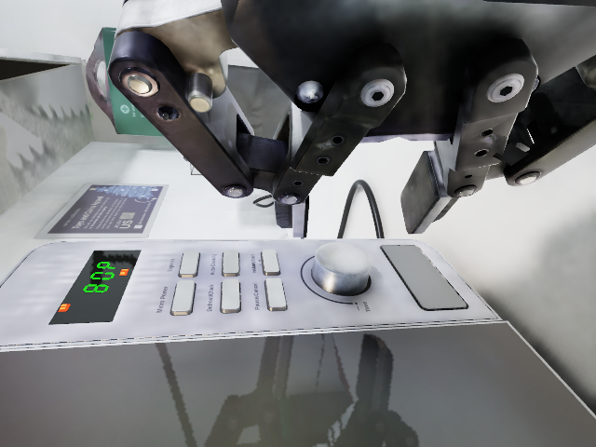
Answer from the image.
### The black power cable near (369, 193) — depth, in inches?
13.8 inches, roughly.

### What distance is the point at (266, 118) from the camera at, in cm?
68.6 centimetres or so.

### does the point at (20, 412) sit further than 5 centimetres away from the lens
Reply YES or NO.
YES.

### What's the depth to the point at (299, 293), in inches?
Roughly 6.9 inches.

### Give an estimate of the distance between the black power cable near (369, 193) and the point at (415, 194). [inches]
Best guess: 8.0 inches.

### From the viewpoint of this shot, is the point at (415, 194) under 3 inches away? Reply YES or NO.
NO.

